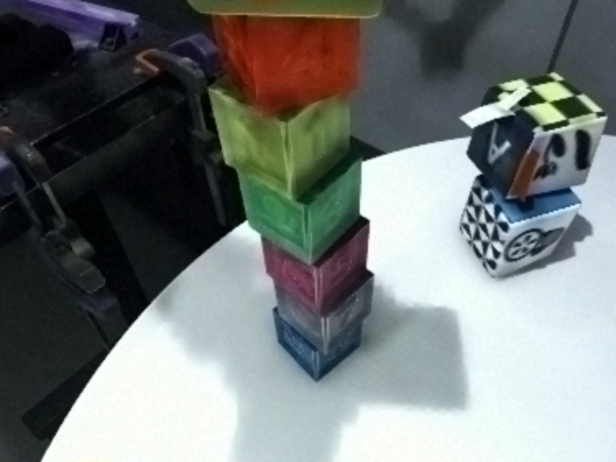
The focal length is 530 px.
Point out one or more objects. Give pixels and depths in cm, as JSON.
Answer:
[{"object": "gray block", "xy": [344, 319], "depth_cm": 39.7}, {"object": "pink block", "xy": [339, 257], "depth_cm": 34.6}, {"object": "yellow-green block", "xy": [301, 150], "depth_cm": 27.7}, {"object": "green block", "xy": [337, 191], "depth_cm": 31.3}]

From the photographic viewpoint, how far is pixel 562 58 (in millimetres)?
1157

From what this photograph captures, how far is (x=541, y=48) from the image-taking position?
1.18 metres

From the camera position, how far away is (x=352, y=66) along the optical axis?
253 millimetres

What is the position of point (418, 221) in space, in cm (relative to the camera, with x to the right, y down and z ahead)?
(12.1, -1.0, 56.3)

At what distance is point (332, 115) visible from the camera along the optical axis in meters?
0.28

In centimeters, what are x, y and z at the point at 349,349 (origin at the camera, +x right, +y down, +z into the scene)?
(3.8, 10.4, 45.9)

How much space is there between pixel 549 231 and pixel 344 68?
1.030 feet

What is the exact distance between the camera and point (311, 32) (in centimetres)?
23.1

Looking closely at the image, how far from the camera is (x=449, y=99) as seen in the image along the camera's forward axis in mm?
1427

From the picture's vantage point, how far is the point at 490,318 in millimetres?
481

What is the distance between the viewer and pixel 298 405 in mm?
434
